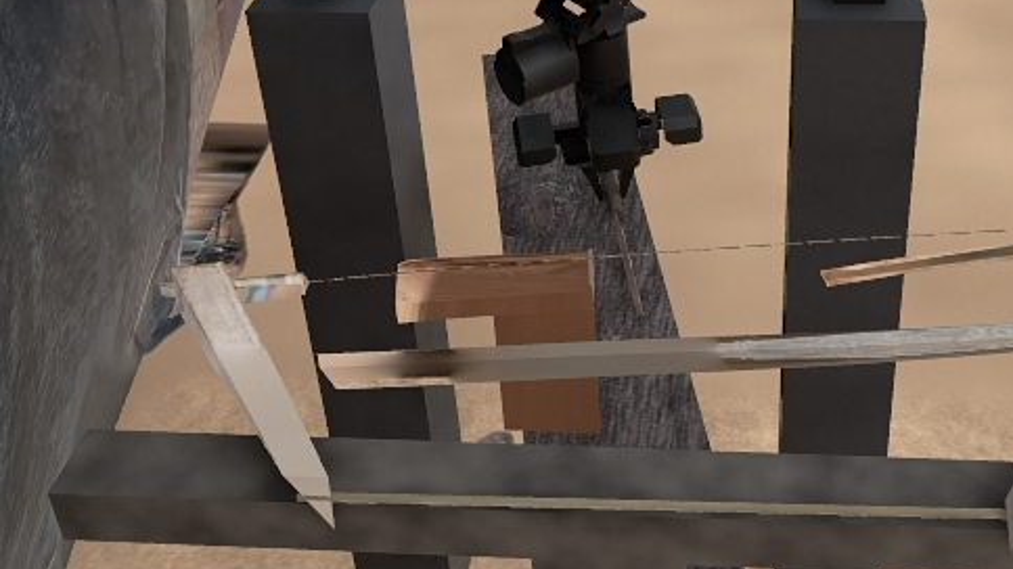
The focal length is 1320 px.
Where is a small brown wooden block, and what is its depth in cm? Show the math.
Position in the image: (536, 312)
Edge pixels: (395, 305), (594, 295)
Size in pixels = sqrt((594 - 395)^2 + (305 - 295)^2) = 199 px
Real size ≈ 15.2 cm
Distance = focal length * real size / size in pixels = 1320 * 15.2 / 199 = 100.8 cm
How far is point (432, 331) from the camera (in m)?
1.776
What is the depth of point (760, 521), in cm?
84.5
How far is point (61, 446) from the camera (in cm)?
166.9
